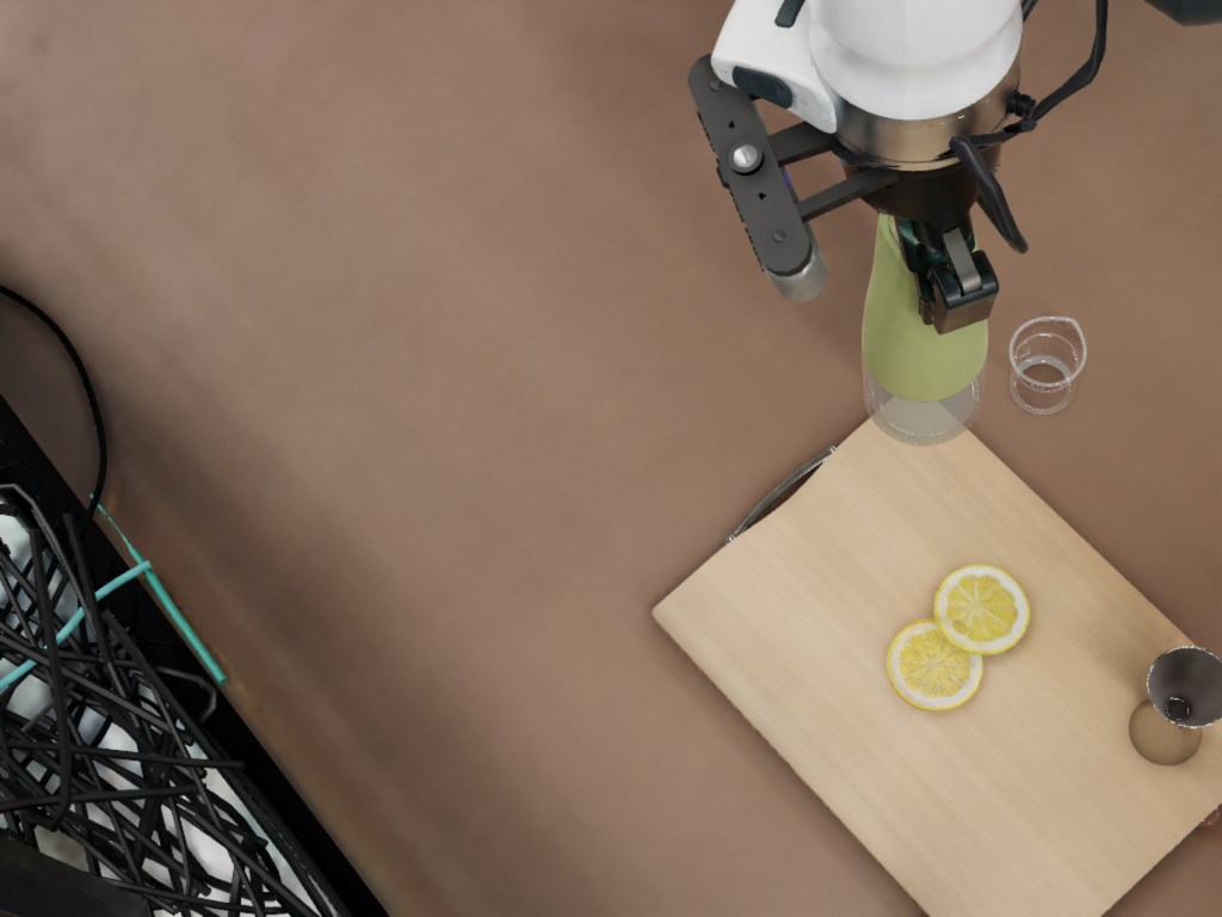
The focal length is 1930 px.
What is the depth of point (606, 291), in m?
1.374
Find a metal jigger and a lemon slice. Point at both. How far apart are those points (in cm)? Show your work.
Metal jigger: at (1179, 701), depth ~ 114.5 cm
Lemon slice: at (914, 658), depth ~ 123.4 cm
Gap in the image plane ~ 14.4 cm
Depth gap = 123.4 - 114.5 = 8.9 cm
Total distance = sqrt(gap in the image plane**2 + depth gap**2) = sqrt(14.4**2 + 8.9**2) = 16.9 cm
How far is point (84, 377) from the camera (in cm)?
140.3
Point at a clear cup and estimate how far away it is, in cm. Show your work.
Pixel: (1045, 377)
Opposite edges: (1011, 365), (1083, 365)
Size in pixels = 1083 - 1011 = 72 px
True size ~ 4.5 cm
Distance from the camera = focal length * true size / size in pixels = 1930 * 4.5 / 72 = 120.6 cm
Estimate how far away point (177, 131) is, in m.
1.474
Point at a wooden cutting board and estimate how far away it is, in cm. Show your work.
Pixel: (827, 616)
Opposite edges: (827, 807), (1097, 551)
Size in pixels = sqrt((1097 - 827)**2 + (807 - 551)**2) = 372 px
True size ~ 24.0 cm
Distance from the camera = focal length * true size / size in pixels = 1930 * 24.0 / 372 = 124.5 cm
